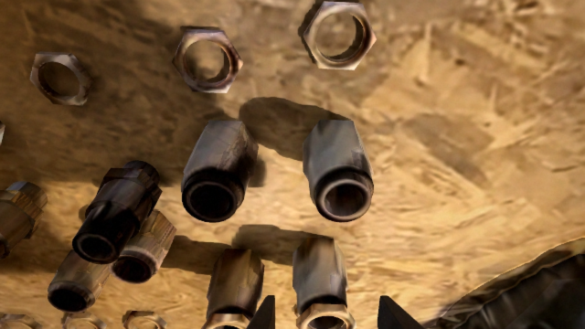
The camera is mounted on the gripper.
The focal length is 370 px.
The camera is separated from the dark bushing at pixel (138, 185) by 166 millimeters.
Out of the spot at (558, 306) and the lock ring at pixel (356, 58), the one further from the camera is the spot at (558, 306).
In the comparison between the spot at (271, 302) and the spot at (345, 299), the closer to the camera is the spot at (271, 302).
